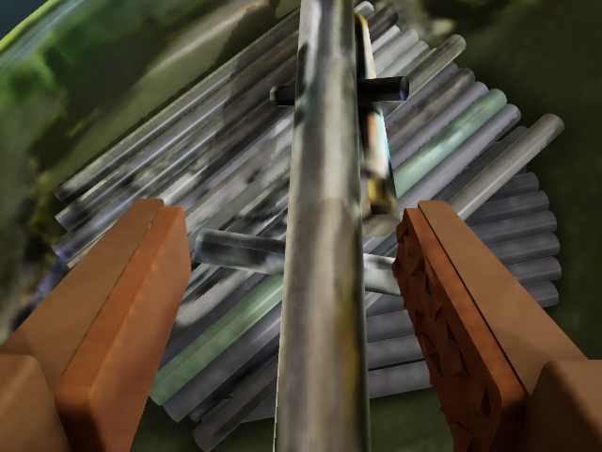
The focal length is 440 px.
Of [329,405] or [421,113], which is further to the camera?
[421,113]

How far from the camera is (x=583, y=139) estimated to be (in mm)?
142

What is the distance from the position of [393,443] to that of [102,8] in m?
0.157

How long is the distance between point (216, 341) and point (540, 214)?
10.8 cm

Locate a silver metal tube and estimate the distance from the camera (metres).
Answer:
[324,340], 0.070 metres

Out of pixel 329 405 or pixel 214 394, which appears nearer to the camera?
pixel 329 405

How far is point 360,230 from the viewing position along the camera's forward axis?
8.6 cm

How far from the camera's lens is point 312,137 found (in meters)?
0.093

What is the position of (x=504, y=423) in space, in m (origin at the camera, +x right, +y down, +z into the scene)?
(0.016, 0.016, 0.036)

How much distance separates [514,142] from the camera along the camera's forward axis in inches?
5.19

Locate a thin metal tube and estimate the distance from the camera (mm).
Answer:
[543, 131], 129 mm

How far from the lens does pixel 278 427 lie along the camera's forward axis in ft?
0.220

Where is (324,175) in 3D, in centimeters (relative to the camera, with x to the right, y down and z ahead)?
(0.5, -1.0, 8.7)

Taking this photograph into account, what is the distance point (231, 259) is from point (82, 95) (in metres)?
0.087

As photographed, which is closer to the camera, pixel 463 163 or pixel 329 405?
pixel 329 405

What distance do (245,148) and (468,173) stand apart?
0.069 m

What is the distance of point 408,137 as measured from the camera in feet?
0.458

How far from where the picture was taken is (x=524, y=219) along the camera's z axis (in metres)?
0.141

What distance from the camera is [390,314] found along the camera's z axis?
0.438ft
